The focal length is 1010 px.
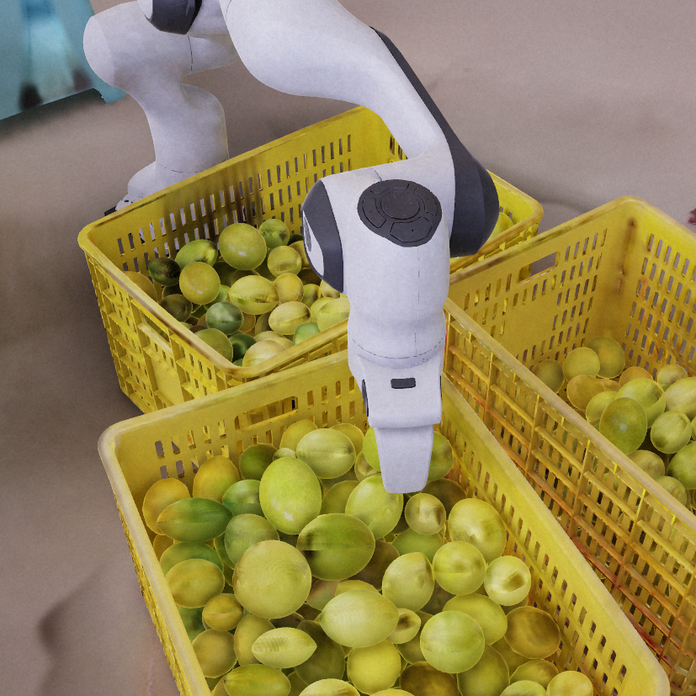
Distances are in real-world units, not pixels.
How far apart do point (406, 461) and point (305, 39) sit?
0.410 meters

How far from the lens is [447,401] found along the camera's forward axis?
1.038m

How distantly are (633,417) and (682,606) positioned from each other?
0.755ft

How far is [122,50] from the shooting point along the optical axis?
1.375m

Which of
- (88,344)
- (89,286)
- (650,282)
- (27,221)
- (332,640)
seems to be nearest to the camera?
(332,640)

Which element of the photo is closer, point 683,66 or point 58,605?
point 58,605

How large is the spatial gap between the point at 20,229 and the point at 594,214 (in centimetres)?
94.7

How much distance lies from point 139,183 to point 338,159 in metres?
0.358

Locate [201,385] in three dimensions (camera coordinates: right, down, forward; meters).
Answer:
(-0.166, 0.042, 1.159)

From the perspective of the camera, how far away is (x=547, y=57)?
7.000 ft

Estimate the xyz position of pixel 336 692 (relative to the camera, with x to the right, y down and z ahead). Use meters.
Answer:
(-0.010, 0.287, 0.842)

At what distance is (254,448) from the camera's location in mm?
1054

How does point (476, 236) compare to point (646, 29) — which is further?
point (646, 29)

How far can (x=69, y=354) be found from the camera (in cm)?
147.0

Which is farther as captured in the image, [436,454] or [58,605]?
[58,605]

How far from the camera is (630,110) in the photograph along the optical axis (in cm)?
197.4

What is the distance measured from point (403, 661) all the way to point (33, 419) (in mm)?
665

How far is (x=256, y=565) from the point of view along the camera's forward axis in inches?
35.46

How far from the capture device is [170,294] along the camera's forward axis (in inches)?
52.34

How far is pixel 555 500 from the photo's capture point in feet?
3.631

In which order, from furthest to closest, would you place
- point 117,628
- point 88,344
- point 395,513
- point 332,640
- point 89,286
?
point 89,286, point 88,344, point 117,628, point 395,513, point 332,640

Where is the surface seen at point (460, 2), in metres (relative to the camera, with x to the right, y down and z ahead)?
(0.262, -0.800, 2.325)

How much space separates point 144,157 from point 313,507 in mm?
1056
